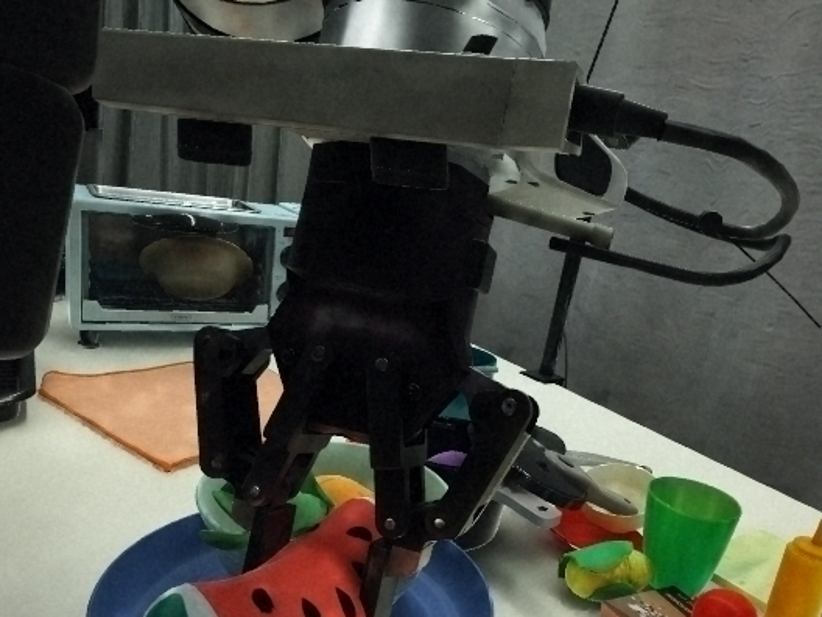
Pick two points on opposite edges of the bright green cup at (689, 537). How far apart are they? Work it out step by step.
Real size ≈ 6.7 cm
Edge pixels: (643, 526), (727, 547)
Size in pixels = √((727 - 643)² + (547 - 526)²) = 87 px
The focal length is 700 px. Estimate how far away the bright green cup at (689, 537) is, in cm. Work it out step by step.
Depth = focal length × real size / size in pixels = 700 × 6.7 / 87 = 53.9 cm
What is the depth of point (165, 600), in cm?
18.7
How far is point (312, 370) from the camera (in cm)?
25.9
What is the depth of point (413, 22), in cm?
23.2
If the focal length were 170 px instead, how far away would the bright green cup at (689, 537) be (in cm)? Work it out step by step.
Depth = focal length × real size / size in pixels = 170 × 6.7 / 87 = 13.1 cm
